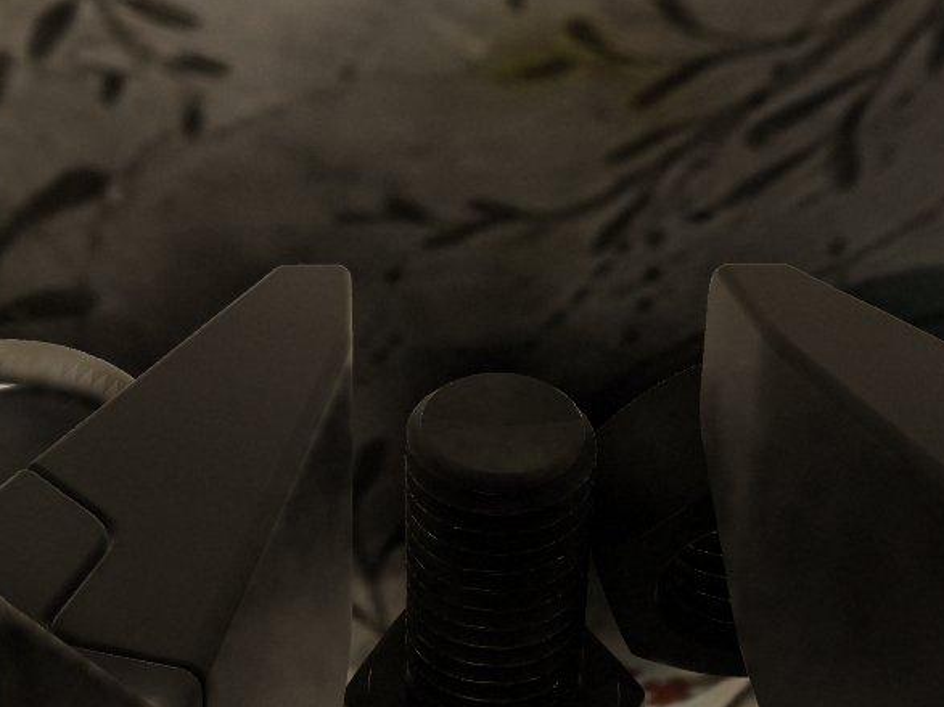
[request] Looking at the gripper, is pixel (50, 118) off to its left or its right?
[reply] The answer is left.
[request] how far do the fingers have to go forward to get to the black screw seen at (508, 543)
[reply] Around 0.9 cm to go.
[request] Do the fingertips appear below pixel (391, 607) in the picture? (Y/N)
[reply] N.
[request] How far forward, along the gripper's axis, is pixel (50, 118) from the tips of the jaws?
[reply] 1.4 cm in the pointing direction.
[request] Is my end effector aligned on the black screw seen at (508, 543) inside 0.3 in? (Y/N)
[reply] N
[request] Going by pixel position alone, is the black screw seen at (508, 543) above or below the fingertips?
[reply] In the camera image, the black screw seen at (508, 543) is below the fingertips.
